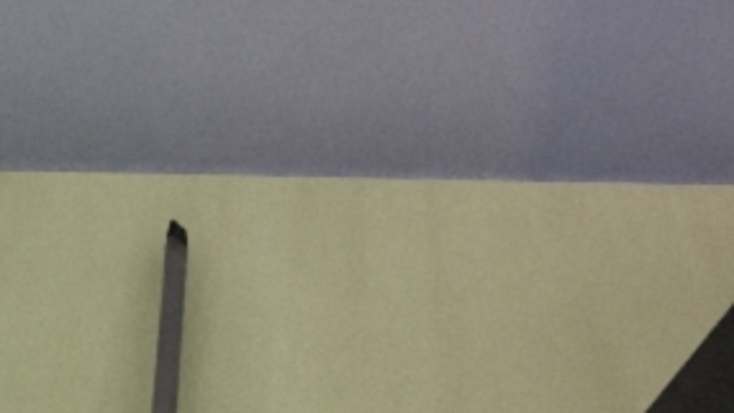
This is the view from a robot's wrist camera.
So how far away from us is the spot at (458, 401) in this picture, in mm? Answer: 292
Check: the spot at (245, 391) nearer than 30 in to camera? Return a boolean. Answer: true
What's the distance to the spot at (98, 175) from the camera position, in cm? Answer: 34.6
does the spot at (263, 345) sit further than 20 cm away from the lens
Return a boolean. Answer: true
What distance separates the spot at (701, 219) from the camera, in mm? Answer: 345
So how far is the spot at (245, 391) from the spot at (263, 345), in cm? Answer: 1.4
